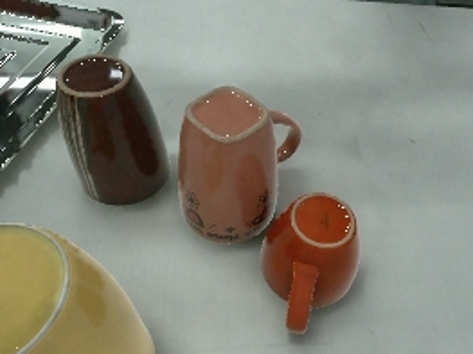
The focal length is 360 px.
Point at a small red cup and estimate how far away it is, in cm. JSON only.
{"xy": [321, 221], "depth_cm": 20.9}
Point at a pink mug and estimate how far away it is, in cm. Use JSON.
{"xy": [240, 164], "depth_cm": 20.3}
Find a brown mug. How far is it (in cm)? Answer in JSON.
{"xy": [94, 90], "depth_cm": 20.9}
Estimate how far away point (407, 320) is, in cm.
23.5
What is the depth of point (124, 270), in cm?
23.6
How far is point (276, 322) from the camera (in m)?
0.226
